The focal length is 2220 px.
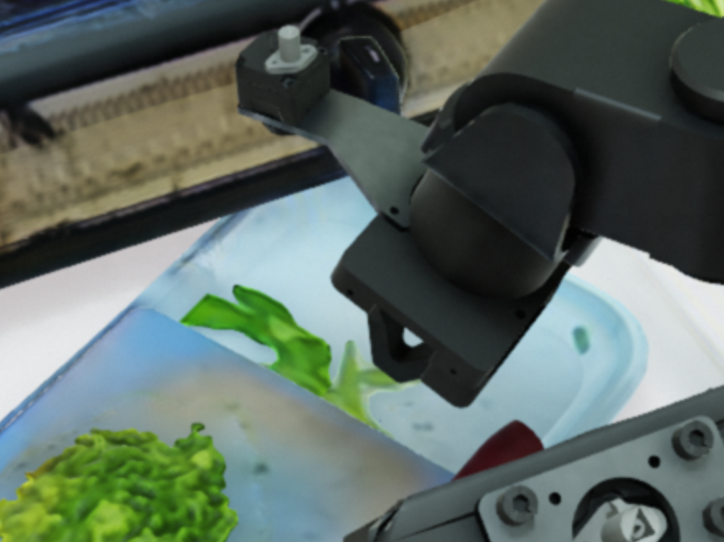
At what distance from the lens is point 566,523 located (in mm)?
402

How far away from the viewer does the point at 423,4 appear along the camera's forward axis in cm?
93.4

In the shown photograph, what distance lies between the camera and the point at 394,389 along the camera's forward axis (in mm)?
894

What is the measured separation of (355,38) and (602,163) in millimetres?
229

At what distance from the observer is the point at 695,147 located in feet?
2.196

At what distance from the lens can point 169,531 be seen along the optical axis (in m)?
0.807

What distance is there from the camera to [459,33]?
37.22 inches

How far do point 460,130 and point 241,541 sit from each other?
191 mm

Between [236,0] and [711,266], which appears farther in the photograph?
[236,0]

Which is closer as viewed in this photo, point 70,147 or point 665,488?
point 665,488

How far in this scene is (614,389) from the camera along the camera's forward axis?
0.881 metres

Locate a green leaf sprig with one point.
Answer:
(310, 373)

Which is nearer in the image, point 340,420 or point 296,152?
point 340,420

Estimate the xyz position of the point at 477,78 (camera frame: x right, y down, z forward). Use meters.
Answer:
(0.037, -0.061, 0.702)

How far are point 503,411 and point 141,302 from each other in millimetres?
154

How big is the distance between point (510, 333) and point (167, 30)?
0.699 feet

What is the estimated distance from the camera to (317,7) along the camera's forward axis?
0.913m

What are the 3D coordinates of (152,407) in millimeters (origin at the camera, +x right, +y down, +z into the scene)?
(-80, 52, 854)
